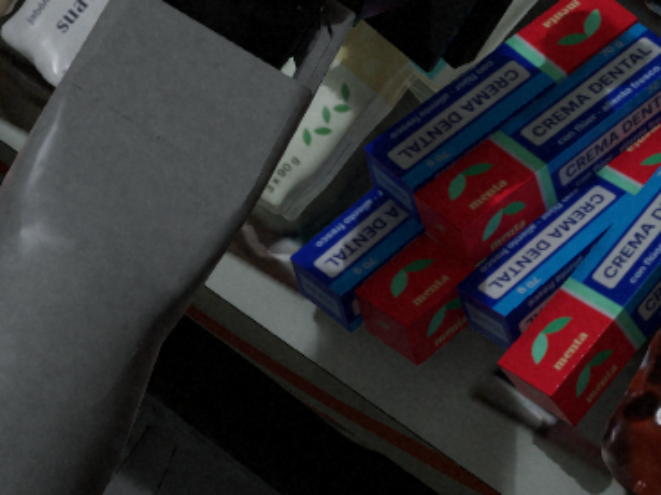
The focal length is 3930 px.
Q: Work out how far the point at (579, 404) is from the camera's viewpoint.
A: 180 cm
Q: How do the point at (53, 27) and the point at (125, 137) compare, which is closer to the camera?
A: the point at (125, 137)
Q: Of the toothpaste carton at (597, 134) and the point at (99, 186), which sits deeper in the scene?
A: the toothpaste carton at (597, 134)
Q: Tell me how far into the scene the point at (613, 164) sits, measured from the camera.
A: 185 cm
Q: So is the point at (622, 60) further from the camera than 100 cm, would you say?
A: yes
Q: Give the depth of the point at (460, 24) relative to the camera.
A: 173 cm
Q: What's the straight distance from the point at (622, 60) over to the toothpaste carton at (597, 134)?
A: 4 cm
